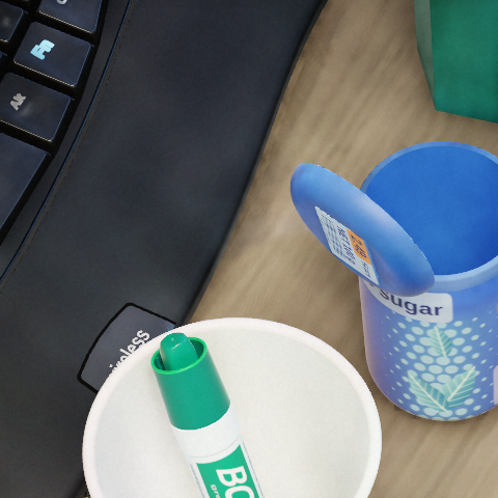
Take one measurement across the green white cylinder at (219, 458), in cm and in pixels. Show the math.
Physical size: about 1.8 cm
Edge pixels: (190, 470), (246, 449)
Size in the image = sqrt((246 - 190)^2 + (470 - 449)^2) = 60 px
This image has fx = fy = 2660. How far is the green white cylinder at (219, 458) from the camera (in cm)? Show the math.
Distance = focal length * physical size / size in the image = 2660 * 1.8 / 60 = 79.8 cm
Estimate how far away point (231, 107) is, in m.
0.970
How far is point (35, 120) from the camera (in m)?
0.950
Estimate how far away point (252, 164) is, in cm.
96.1
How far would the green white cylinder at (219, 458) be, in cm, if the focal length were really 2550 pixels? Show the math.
Distance = focal length * physical size / size in the image = 2550 * 1.8 / 60 = 76.5 cm
